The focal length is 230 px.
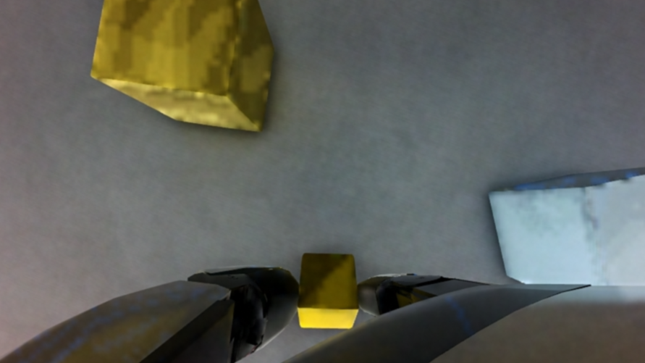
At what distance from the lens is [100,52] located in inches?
4.05

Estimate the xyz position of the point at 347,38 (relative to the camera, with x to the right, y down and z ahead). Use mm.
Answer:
(18, -101, 164)

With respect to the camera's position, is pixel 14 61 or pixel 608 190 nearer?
pixel 608 190

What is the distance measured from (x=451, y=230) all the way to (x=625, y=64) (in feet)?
0.560

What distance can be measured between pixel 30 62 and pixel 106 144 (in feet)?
0.260

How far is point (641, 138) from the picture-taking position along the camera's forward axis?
158 millimetres

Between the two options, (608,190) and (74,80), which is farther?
(74,80)

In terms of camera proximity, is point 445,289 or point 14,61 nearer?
point 445,289

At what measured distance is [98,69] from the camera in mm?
103

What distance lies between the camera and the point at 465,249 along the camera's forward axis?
0.154 meters

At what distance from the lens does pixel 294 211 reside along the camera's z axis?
15.7 cm

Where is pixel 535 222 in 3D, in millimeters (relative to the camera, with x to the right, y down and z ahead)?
(117, 22, 123)

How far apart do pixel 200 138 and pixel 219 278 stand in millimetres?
114

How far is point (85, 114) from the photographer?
0.162 meters

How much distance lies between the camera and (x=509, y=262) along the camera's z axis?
148mm

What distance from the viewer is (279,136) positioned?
160 mm

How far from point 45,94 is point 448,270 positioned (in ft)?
0.996
